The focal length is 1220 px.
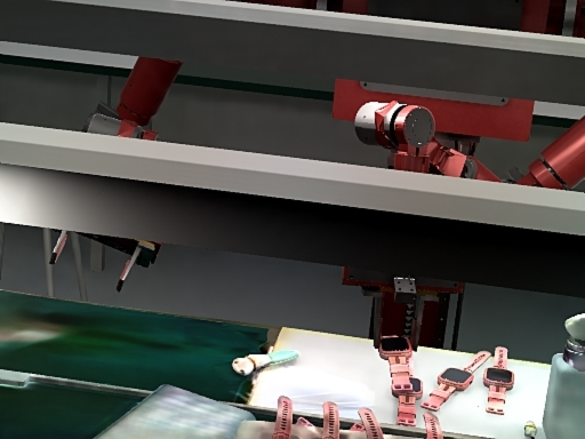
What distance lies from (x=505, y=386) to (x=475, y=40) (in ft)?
1.685

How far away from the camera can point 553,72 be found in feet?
5.104

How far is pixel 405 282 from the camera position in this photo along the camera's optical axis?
1.605 meters

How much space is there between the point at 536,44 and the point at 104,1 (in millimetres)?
569

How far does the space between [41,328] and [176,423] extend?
39.7cm

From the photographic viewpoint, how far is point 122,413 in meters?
1.583

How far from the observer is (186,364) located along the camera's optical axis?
1.764 m

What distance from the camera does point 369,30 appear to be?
1576 millimetres

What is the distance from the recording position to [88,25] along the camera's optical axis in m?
1.631

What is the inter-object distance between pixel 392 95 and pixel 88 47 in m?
0.484

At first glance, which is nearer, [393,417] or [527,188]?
[527,188]

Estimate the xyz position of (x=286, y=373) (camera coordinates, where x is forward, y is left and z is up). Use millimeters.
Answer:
(1758, 9, -222)

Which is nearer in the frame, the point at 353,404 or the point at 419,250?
the point at 419,250

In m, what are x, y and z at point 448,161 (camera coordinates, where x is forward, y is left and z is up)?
(1.703, -0.218, 0.081)

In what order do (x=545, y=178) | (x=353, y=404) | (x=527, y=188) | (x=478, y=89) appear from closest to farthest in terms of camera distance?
(x=527, y=188)
(x=478, y=89)
(x=353, y=404)
(x=545, y=178)

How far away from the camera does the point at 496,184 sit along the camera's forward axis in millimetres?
874

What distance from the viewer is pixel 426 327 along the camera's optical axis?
227.6 cm
